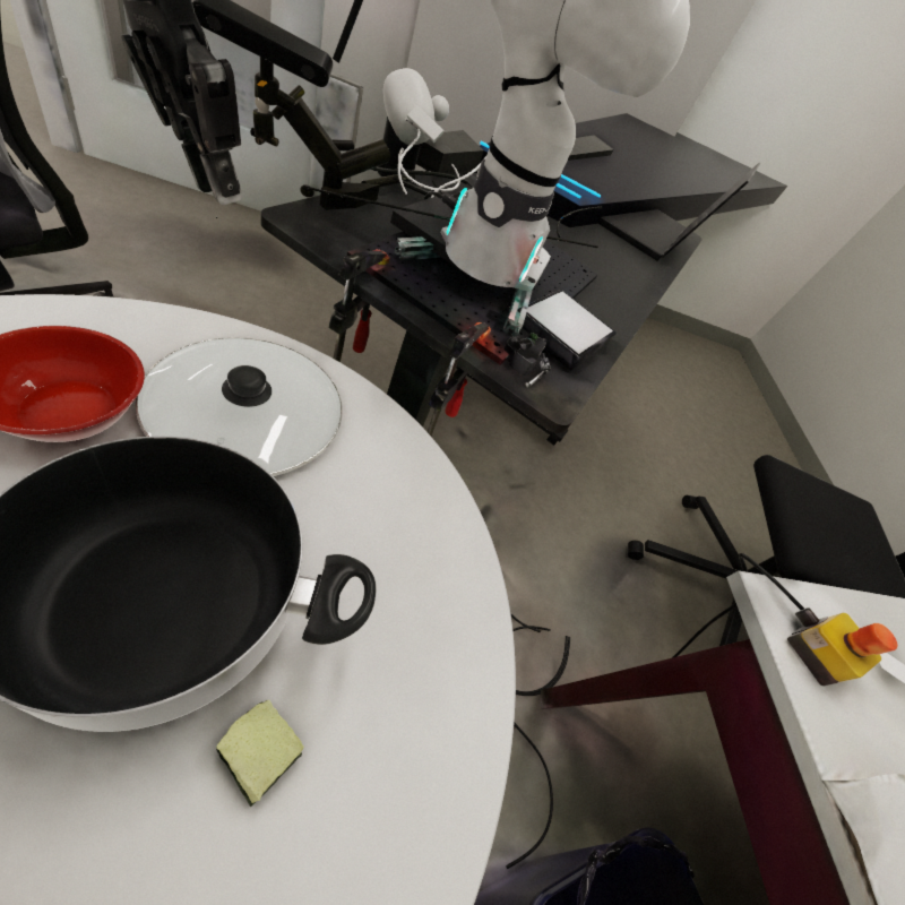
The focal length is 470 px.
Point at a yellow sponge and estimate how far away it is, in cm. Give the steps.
Position in the image: (257, 734)
Edge pixels: (235, 721), (279, 777)
Size in pixels = √((279 - 235)² + (777 - 721)²) = 71 px
Actual size ≈ 6.0 cm
Distance from the camera = focal length × actual size / size in pixels = 470 × 6.0 / 71 = 39.7 cm
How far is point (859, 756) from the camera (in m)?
0.630
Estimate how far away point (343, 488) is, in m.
0.609
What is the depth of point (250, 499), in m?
0.519
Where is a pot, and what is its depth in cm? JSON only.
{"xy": [204, 570], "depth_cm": 49.1}
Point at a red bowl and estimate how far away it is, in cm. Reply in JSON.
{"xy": [39, 382], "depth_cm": 54.9}
